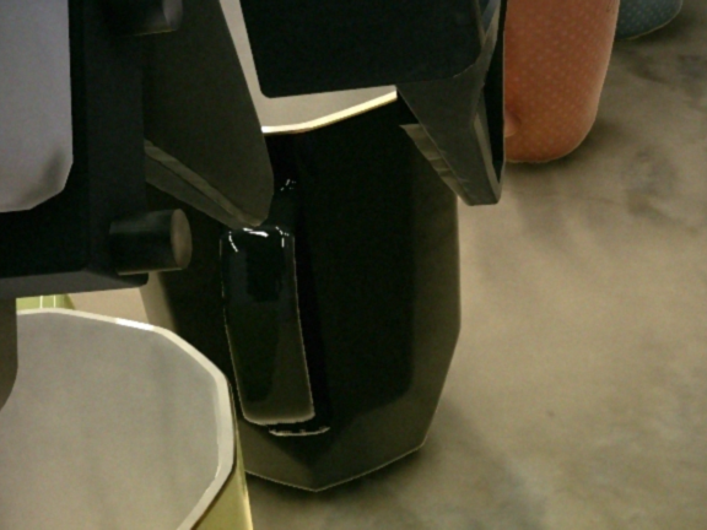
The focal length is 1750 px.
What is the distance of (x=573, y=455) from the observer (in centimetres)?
44.7

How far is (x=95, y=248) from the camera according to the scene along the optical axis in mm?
116

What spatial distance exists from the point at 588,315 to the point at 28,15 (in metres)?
0.410

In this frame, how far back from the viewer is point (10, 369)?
0.133 m

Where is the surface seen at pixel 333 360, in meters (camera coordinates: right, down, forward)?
(-0.005, 0.022, 0.405)

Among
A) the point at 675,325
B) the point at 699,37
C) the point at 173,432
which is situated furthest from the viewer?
the point at 699,37

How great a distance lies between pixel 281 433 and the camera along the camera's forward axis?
1.359ft

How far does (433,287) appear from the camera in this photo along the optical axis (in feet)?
1.360

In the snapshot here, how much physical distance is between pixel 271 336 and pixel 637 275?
18.7 centimetres

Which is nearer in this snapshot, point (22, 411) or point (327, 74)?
point (327, 74)

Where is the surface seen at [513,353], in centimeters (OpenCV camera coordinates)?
(4.5, 2.5, 48.5)

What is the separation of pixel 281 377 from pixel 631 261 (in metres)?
0.186

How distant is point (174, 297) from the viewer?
0.406 m

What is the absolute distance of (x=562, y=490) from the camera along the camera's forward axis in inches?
17.19

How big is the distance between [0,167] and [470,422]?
1.230ft

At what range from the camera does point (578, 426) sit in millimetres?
456

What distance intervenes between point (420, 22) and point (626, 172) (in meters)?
0.409

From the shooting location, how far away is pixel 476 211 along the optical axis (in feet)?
1.795

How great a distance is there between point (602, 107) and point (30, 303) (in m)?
0.296

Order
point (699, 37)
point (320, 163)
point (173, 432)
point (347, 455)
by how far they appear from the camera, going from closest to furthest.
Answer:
point (173, 432)
point (320, 163)
point (347, 455)
point (699, 37)

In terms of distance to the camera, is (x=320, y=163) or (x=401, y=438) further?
(x=401, y=438)

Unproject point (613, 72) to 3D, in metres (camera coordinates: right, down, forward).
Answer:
(0.091, -0.068, 0.613)

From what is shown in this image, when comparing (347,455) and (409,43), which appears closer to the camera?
(409,43)
